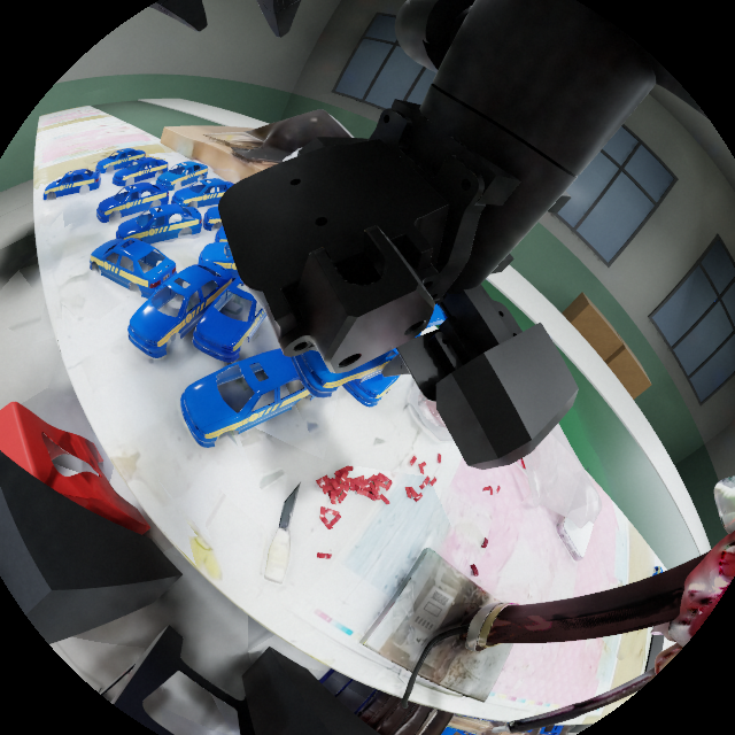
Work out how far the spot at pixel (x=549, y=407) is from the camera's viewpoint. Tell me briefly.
Somewhere near 91 mm.

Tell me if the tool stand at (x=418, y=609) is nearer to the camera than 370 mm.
Yes

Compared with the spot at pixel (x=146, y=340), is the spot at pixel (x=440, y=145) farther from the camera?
No

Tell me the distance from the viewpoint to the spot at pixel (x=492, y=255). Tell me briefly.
About 90 mm from the camera.

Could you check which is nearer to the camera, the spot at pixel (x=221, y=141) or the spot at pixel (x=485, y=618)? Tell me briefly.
The nearer one is the spot at pixel (x=485, y=618).

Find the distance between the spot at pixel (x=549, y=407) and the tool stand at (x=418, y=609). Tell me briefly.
195 mm or so.

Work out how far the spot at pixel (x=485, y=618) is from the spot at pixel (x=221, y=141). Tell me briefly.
Around 970 mm.

